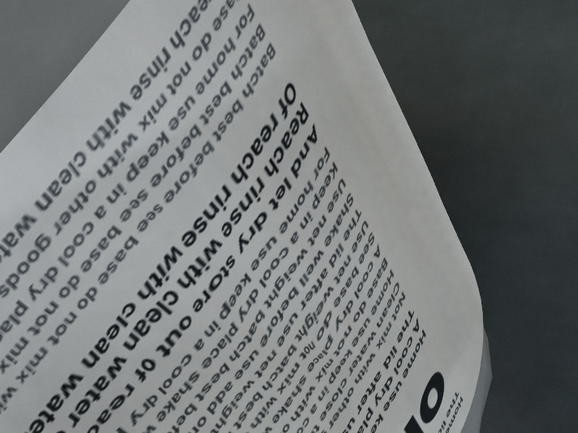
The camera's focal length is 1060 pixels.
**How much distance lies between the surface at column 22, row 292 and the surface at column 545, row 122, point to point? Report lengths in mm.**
Roughly 237 mm.

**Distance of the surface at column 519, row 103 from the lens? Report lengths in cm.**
About 31.4 cm from the camera.

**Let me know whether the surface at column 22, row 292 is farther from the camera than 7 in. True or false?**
false

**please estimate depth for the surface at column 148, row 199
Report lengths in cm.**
Its depth is about 10.2 cm.

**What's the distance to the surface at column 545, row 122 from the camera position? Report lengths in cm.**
Roughly 30.8 cm from the viewpoint.

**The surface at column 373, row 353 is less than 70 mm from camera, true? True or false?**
false

